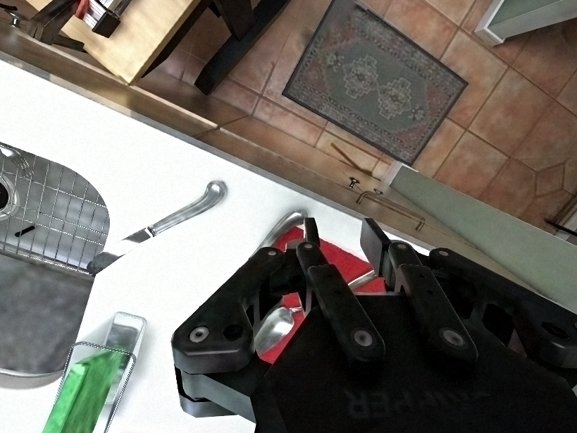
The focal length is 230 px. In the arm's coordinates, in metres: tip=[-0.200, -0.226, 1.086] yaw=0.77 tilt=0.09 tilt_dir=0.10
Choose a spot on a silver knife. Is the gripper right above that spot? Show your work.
Silver knife: pixel (126, 246)
Spot straight below the gripper: (283, 123)
Offset right in the image: about -0.244 m
Offset up in the image: about -0.103 m
Image right, in the arm's axes = (cos(yaw), sin(yaw)) = (cos(0.77), sin(0.77)) = (0.718, 0.696)
Image up, in the arm's axes = (-sin(yaw), cos(yaw)) = (-0.696, 0.718)
Move = offset right * image right + offset up * image up = -0.244 * (0.718, 0.696) + (-0.103) * (-0.696, 0.718) = (-0.104, -0.244) m
Goal = tip + move = (-0.200, -0.226) + (-0.104, -0.244) = (-0.304, -0.470) m
Distance to move = sqrt((-0.104)^2 + (-0.244)^2) = 0.265 m
Lined up (within 0.02 m)? 0.265 >= 0.02, so no
